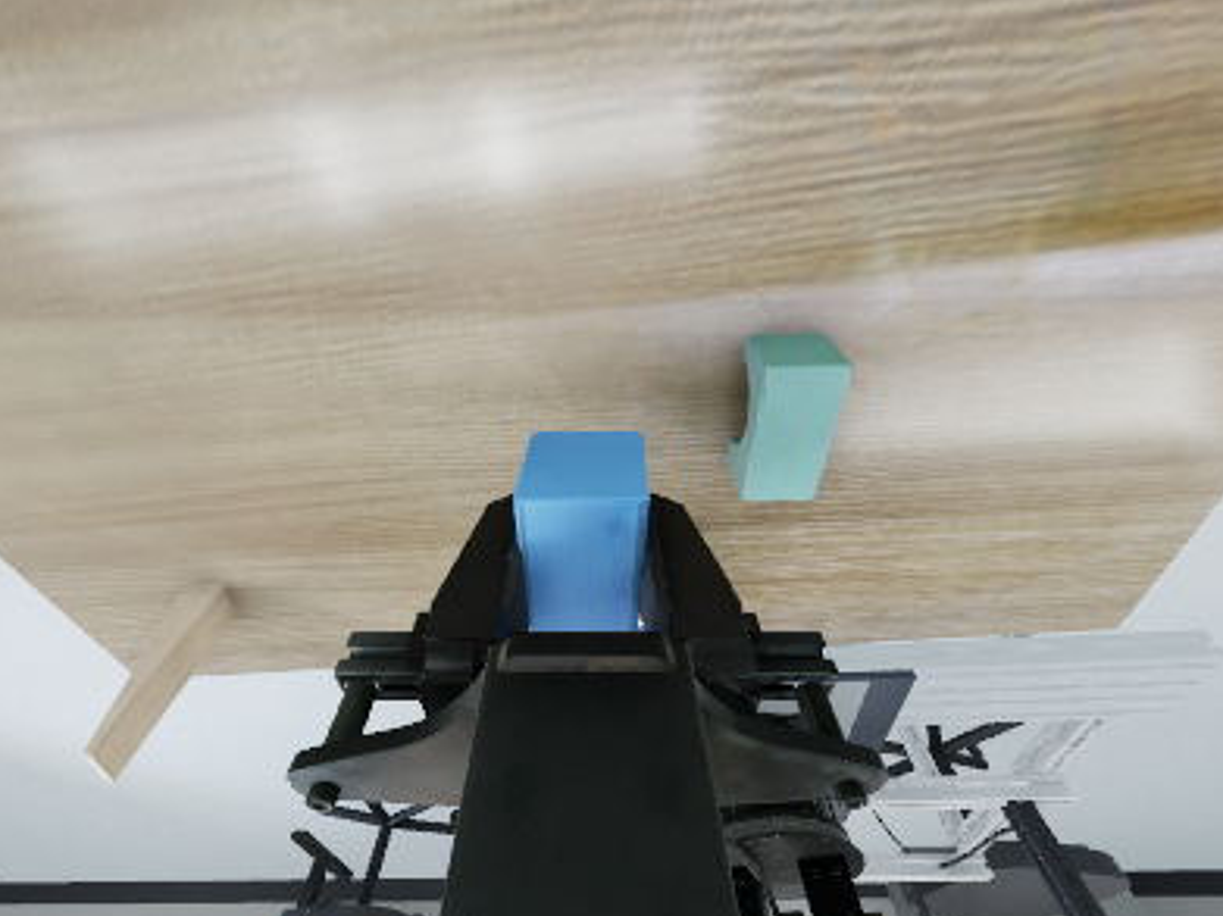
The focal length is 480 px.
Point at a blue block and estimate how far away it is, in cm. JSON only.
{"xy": [561, 536], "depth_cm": 10.9}
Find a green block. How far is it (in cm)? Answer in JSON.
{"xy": [789, 392], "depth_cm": 17.1}
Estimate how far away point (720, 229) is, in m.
0.170
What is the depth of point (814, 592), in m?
0.276
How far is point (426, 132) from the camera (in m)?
0.155
